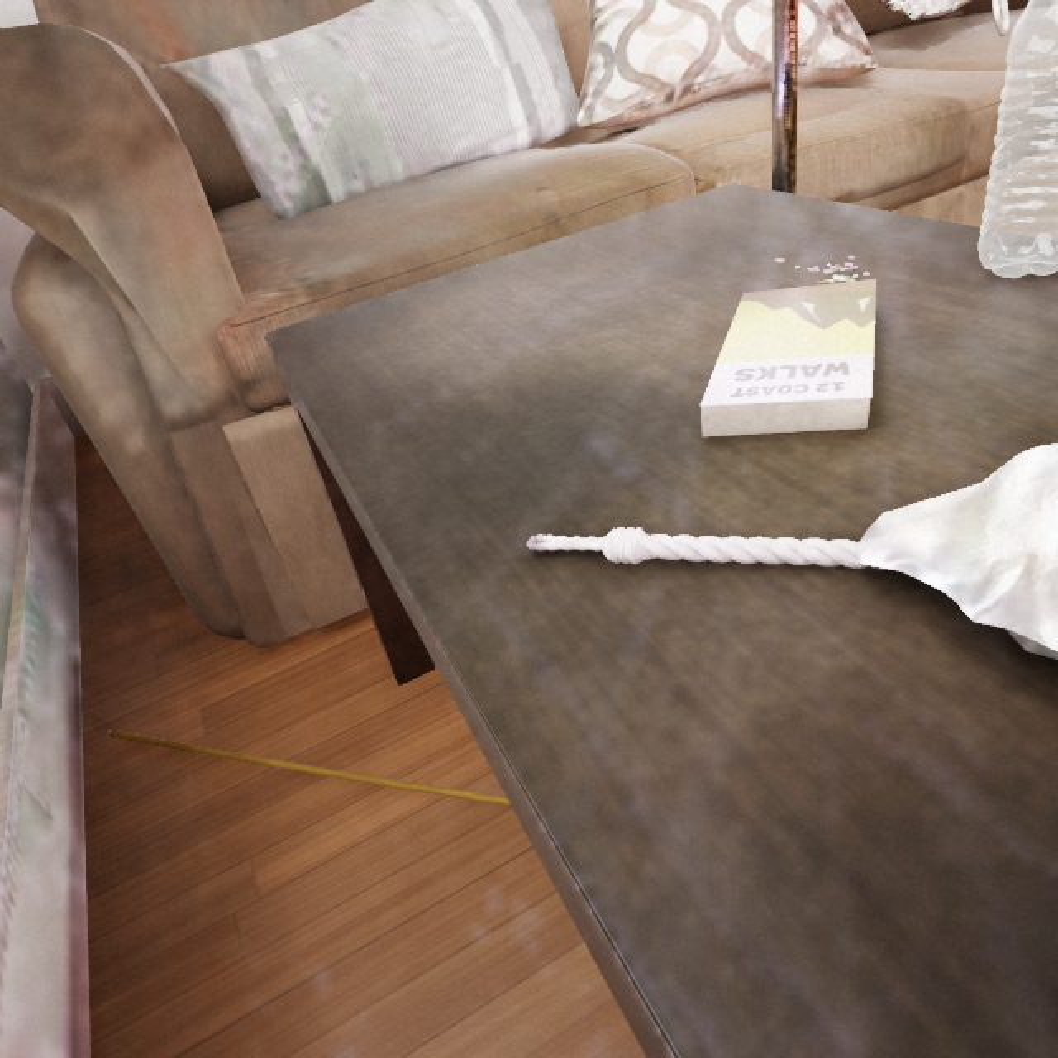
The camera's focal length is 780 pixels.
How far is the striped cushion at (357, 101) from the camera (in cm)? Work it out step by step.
True size ≈ 56.9 cm
Edges: (233, 137), (561, 43)
Apparent size = √((561 − 233)² + (137 − 43)²) = 341 px
Distance from the camera = focal length × true size ÷ apparent size = 780 × 56.9 ÷ 341 = 130.2 cm
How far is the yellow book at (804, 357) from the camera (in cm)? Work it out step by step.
True size ≈ 8.7 cm
Edges: (717, 362), (872, 354)
Apparent size = √((872 − 717)² + (362 − 354)²) = 155 px
Distance from the camera = focal length × true size ÷ apparent size = 780 × 8.7 ÷ 155 = 43.8 cm
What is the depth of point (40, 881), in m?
0.72
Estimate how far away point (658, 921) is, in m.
0.23
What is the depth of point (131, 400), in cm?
87.9
